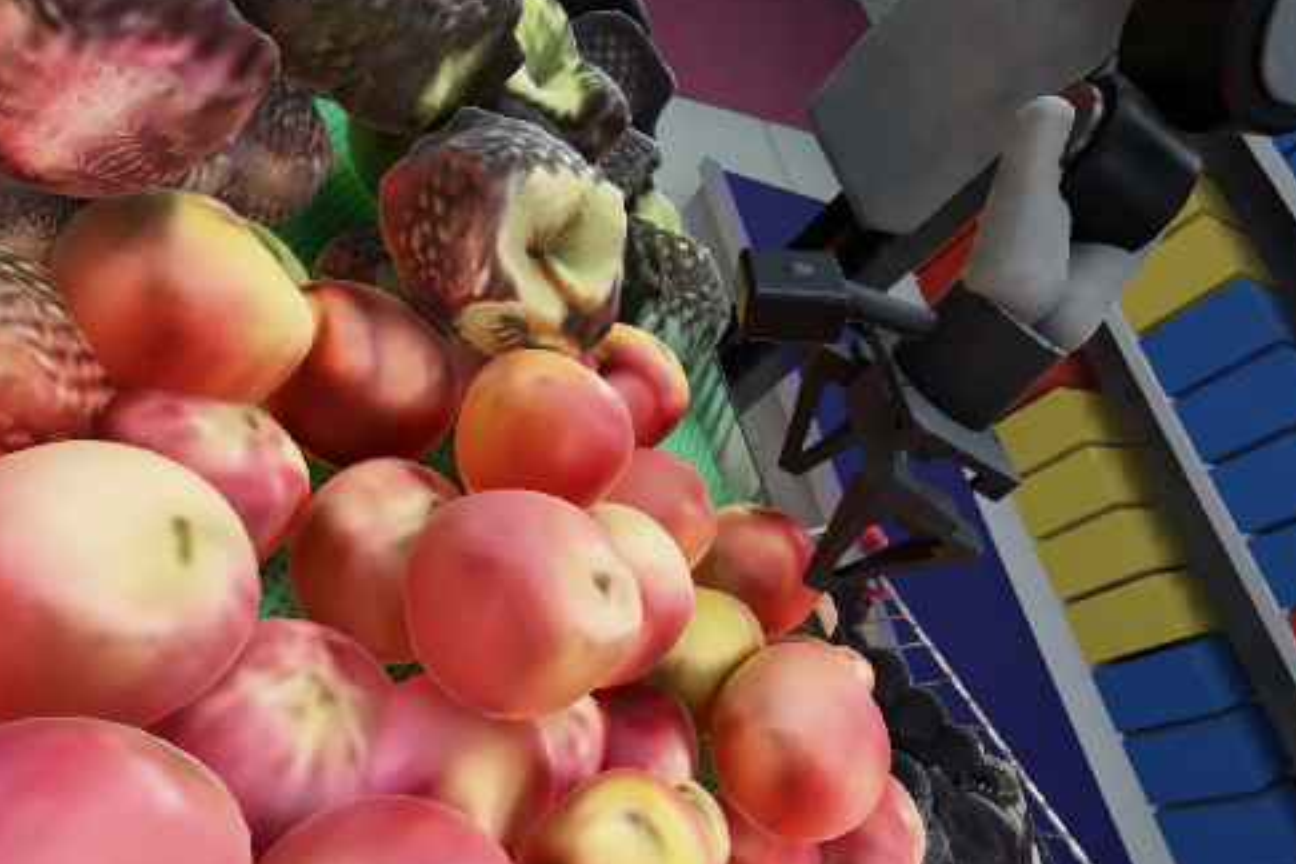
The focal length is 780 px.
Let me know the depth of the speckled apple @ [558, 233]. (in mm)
Around 294 millimeters.
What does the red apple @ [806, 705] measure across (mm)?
Around 78 millimeters.
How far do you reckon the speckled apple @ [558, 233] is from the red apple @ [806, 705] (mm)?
Around 206 millimeters.
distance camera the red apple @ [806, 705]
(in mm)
Around 307 millimeters.
